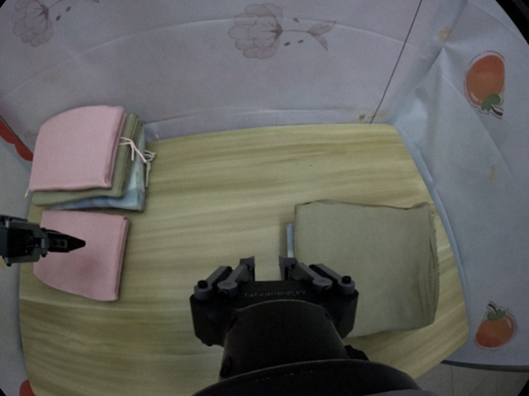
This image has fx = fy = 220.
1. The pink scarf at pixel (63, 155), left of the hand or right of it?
left
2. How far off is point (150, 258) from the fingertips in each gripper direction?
left: 19.5 centimeters, down: 4.7 centimeters, forward: 12.7 centimeters
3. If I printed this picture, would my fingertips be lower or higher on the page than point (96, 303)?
higher
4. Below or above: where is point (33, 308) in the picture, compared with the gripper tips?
below
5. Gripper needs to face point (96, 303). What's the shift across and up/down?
left: 30.4 centimeters, down: 13.4 centimeters
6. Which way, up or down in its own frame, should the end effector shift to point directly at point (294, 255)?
down
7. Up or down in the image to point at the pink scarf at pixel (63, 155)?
up
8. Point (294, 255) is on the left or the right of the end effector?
right
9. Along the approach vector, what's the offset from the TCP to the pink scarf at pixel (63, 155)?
8.5 centimeters
